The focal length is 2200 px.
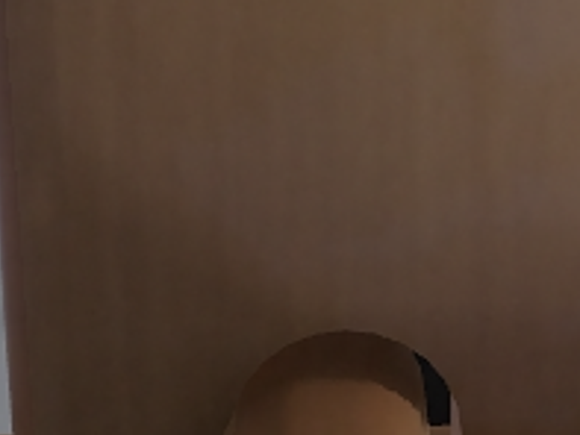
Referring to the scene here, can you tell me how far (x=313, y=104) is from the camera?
8.3 centimetres

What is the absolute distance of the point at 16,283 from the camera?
0.087m

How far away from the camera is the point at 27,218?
0.281 ft

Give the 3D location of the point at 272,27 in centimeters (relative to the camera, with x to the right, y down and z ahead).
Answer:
(-0.1, -0.7, 8.2)

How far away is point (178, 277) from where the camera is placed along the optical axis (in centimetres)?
8.6

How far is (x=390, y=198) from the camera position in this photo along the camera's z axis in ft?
0.277

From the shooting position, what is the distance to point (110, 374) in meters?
0.088

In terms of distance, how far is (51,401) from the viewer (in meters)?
0.088

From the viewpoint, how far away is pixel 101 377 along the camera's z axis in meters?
0.088

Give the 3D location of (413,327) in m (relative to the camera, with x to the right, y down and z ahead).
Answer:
(0.005, 0.004, 0.087)

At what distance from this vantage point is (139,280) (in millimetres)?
86

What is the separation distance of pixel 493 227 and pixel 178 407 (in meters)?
0.015

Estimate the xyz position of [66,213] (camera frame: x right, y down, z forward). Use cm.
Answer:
(-0.9, 0.0, 8.5)
